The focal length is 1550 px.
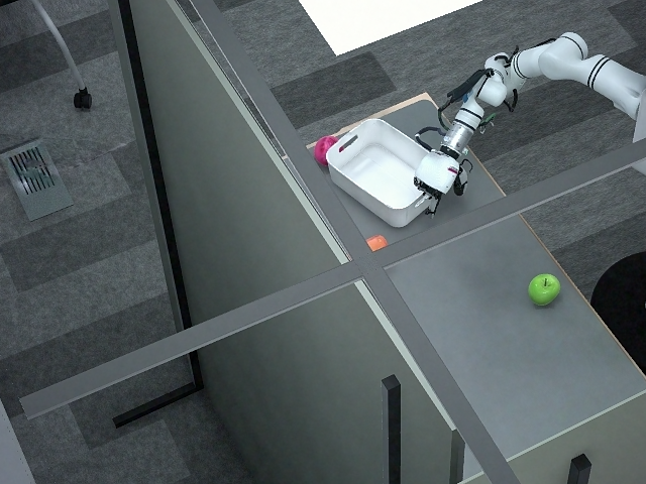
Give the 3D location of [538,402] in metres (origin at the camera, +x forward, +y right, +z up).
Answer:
(3.663, 0.510, -0.381)

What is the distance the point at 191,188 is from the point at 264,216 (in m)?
0.597

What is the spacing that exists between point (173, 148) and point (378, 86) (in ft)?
6.148

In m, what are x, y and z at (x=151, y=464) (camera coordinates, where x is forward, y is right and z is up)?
(4.495, -0.496, -0.645)

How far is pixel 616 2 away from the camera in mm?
5545

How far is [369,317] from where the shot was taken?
2.608 m

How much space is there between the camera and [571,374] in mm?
3706

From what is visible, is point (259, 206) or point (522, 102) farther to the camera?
point (522, 102)

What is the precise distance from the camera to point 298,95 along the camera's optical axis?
17.507 feet

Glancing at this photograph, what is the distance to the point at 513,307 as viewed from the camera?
3829 millimetres

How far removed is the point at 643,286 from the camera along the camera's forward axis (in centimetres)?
453.9

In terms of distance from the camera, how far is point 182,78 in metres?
3.188

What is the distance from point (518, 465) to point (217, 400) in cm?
217.2

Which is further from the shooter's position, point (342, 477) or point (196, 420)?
point (196, 420)

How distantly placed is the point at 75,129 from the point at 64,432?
118.4 centimetres

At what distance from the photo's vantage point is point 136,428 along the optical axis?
457.0cm

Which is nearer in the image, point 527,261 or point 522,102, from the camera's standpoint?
point 527,261
